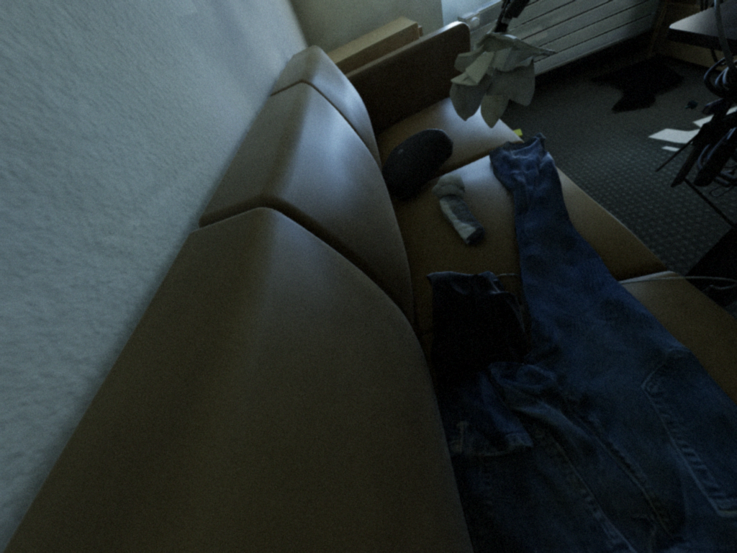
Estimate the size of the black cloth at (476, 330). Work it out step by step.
Physical span ≈ 17.0 cm
Endpoints: (474, 274), (479, 371)
Apparent span = sqrt((479 - 474)^2 + (371 - 274)^2) = 97 px
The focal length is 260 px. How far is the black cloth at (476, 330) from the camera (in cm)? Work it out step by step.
Distance = focal length * physical span / apparent span = 260 * 17.0 / 97 = 45.6 cm
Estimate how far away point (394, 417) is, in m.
0.264
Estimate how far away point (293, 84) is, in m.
0.726
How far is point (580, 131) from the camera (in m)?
1.446
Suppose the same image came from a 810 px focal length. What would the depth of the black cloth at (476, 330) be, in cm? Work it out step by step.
Distance = focal length * physical span / apparent span = 810 * 17.0 / 97 = 142.0 cm
